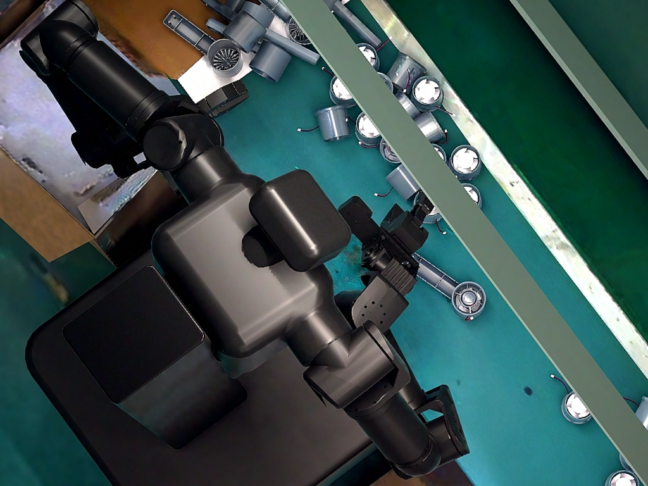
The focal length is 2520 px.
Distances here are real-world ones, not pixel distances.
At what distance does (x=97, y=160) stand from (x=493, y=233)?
1.230m

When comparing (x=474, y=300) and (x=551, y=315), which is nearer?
(x=551, y=315)

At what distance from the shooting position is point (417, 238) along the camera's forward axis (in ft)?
14.209

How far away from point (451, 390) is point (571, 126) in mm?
531

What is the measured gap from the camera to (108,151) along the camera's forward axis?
14.394 ft

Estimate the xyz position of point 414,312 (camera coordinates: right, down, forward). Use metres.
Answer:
(0.163, 0.126, 4.542)

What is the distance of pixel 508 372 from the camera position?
14.825ft

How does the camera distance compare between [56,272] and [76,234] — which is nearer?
[76,234]

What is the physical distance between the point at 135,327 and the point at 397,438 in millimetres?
492

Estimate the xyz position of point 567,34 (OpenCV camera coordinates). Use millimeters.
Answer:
(323, -277, 3337)

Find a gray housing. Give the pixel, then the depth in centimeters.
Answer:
(244, 33), 450.8 centimeters

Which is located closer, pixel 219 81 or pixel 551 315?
pixel 551 315

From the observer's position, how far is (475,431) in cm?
450.5

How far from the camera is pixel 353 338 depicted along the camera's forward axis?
4.005m

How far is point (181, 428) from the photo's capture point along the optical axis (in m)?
4.634

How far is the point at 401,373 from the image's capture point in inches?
158.45

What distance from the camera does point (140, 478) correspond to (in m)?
4.889

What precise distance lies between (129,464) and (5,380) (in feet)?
1.569
